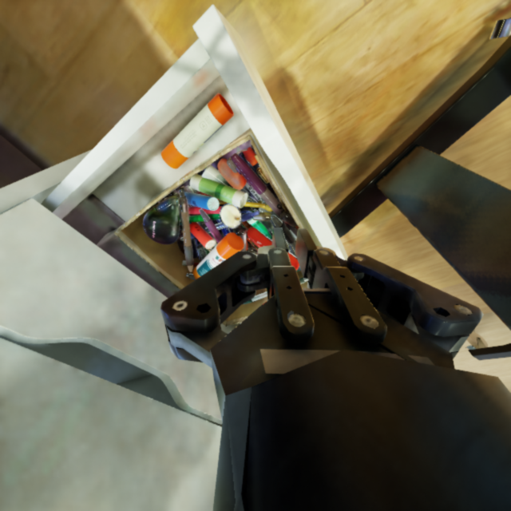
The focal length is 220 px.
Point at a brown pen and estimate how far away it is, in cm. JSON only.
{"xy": [183, 208], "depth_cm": 25.9}
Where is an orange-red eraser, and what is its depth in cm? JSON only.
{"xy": [227, 172], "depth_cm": 25.6}
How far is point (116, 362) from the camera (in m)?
0.403
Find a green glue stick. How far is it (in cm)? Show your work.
Location: (203, 186)
Endpoints: (190, 181), (246, 200)
Span in the image = √((246 − 190)² + (200 − 181)²) = 59 px
Actual span ≈ 7.6 cm
Depth = focal length × actual span ÷ span in the image = 220 × 7.6 ÷ 59 = 28.3 cm
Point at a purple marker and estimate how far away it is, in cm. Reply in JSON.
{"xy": [271, 202], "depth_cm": 26.0}
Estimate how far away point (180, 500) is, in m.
0.211
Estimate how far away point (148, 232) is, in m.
0.291
